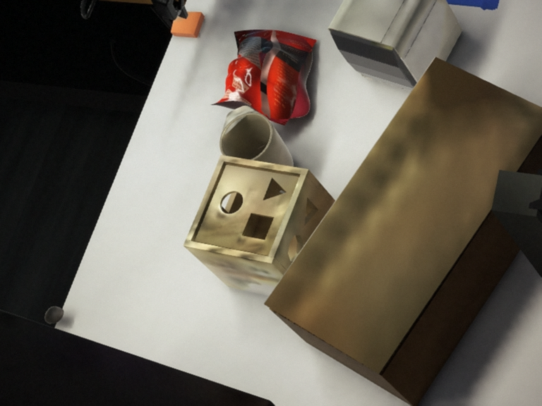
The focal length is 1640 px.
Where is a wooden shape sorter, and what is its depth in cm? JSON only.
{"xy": [214, 224], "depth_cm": 220.6}
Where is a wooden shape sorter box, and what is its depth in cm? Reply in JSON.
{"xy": [301, 226], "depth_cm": 218.5}
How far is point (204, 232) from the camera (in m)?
2.207
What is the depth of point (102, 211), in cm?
247.3
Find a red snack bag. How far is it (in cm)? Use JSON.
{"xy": [259, 63], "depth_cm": 237.7}
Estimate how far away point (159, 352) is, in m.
2.316
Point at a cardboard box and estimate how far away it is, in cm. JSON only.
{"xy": [414, 206], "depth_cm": 209.3}
